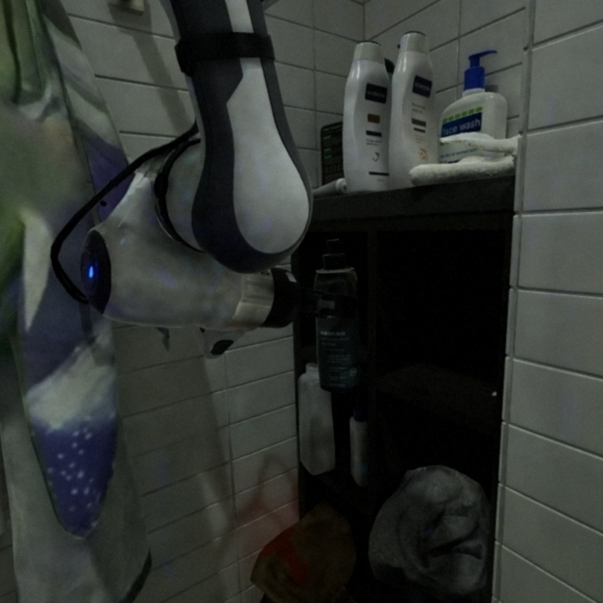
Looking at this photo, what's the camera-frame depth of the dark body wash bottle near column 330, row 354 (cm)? 57.7
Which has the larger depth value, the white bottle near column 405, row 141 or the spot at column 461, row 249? spot at column 461, row 249
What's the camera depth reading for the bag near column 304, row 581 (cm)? 69.8
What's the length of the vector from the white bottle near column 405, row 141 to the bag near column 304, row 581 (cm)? 73.4
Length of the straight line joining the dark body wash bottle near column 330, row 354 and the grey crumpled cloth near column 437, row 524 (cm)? 28.8
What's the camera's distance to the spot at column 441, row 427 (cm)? 76.8
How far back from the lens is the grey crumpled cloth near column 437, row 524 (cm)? 58.7
